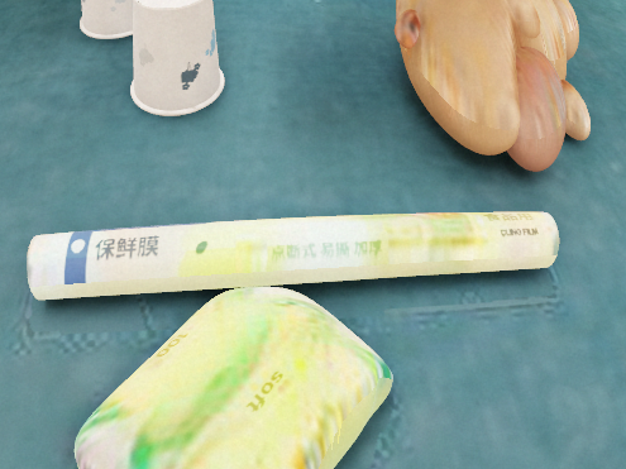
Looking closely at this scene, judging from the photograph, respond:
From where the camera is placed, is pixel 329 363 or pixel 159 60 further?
pixel 159 60

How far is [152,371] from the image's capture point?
0.793 feet

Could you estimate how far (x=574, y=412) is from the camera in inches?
11.26

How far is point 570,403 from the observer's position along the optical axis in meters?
0.289

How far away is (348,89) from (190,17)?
0.470ft

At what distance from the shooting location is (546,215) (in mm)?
327

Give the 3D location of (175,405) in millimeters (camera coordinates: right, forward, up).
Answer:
(-59, 223, -69)

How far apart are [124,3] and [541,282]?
39.7cm

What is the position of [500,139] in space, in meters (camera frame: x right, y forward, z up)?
(0.124, 0.358, 0.065)

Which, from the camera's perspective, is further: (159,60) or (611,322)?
(159,60)

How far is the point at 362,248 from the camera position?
0.301m

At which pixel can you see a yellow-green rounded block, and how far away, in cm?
(288, 408), 22.1 cm

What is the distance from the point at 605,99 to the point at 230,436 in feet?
1.515

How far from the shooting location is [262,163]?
0.379 meters

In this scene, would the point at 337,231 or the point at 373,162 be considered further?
the point at 373,162

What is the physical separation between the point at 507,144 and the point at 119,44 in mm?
330

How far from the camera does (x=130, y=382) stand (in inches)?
9.54

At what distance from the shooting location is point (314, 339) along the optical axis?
9.78 inches
